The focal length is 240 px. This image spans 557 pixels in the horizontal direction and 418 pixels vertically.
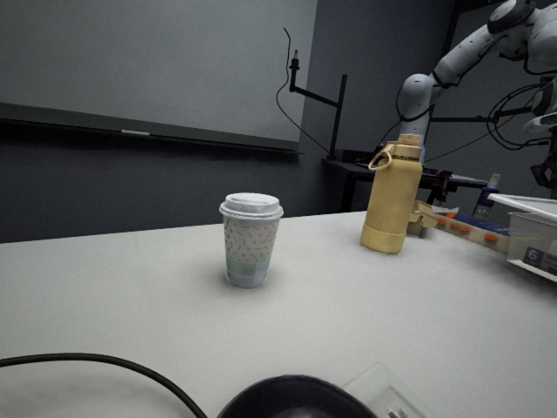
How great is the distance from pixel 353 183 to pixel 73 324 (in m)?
2.022

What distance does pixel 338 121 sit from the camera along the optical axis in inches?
67.05

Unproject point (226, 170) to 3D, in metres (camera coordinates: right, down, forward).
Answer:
(-0.344, -0.257, 1.589)

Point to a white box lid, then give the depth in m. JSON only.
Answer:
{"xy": [524, 204], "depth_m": 0.453}

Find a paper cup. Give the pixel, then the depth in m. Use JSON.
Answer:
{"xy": [244, 238], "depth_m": 0.319}

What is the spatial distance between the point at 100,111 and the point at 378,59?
209.9 centimetres

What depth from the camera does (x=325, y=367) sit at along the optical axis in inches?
9.44

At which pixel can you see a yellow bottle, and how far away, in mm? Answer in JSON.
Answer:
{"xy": [394, 219], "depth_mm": 513}

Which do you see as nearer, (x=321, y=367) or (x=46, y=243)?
(x=321, y=367)

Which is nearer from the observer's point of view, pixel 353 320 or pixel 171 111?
pixel 353 320

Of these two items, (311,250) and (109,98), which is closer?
(311,250)

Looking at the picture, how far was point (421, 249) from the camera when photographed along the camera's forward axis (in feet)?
1.935

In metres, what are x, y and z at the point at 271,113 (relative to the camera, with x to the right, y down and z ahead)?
(-0.050, -0.646, 1.621)

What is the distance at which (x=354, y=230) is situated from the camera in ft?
2.209

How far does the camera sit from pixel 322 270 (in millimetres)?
431

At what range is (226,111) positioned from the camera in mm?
1456

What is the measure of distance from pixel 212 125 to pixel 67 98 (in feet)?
2.163

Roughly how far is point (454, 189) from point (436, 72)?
1.769ft

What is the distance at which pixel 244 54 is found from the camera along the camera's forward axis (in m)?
1.421

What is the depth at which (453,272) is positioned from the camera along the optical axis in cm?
48.7
